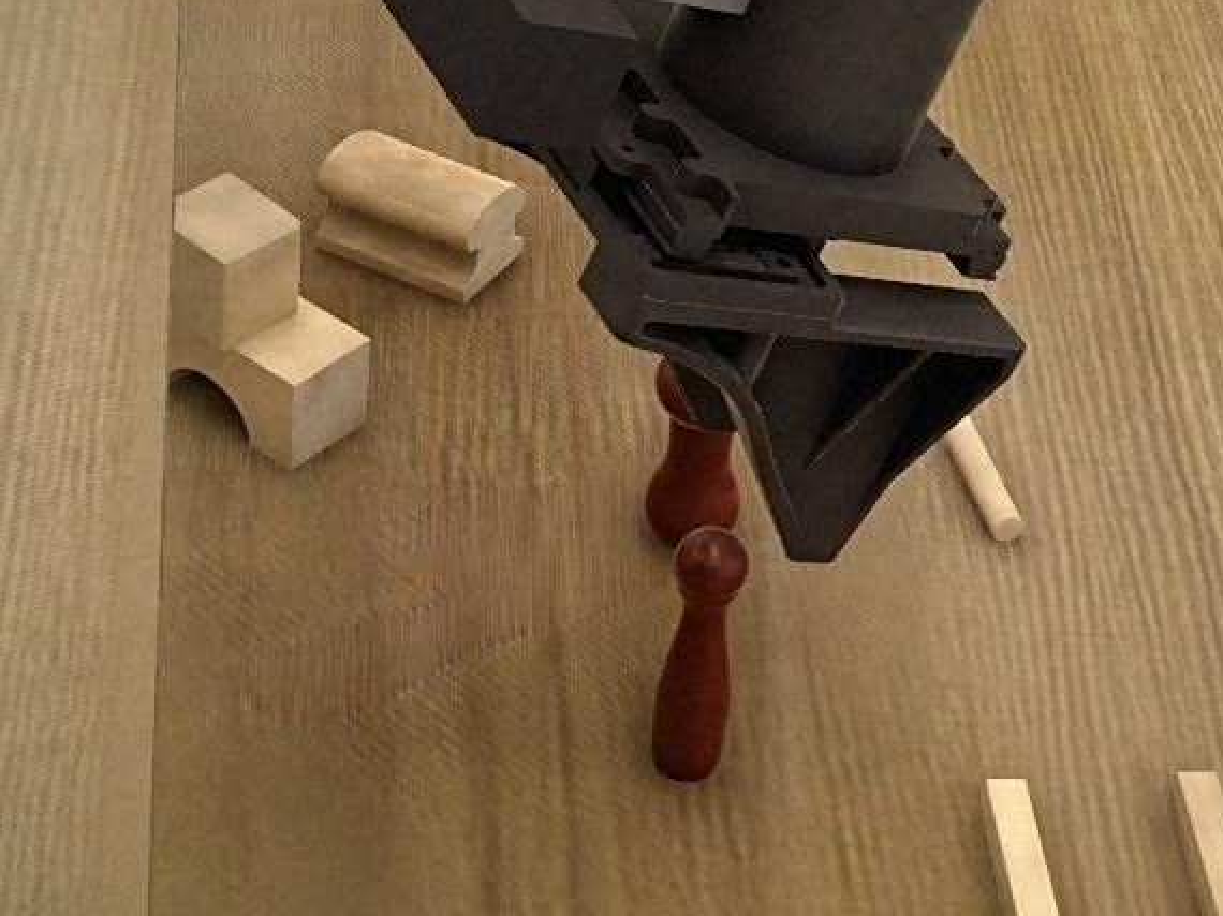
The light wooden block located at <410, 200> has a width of 3.6 cm.
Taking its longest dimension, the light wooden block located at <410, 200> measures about 6.2 cm.
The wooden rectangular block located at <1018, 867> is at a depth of 82.0 cm.
